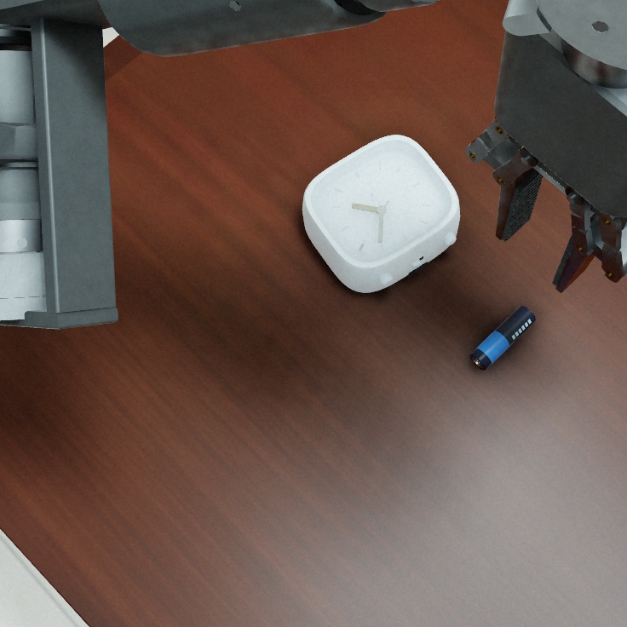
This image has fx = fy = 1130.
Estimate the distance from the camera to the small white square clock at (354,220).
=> I'd estimate 732 millimetres.
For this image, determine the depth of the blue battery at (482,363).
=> 712 millimetres, roughly.
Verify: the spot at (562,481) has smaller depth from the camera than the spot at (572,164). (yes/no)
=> No
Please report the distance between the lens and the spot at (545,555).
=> 680 millimetres, roughly.
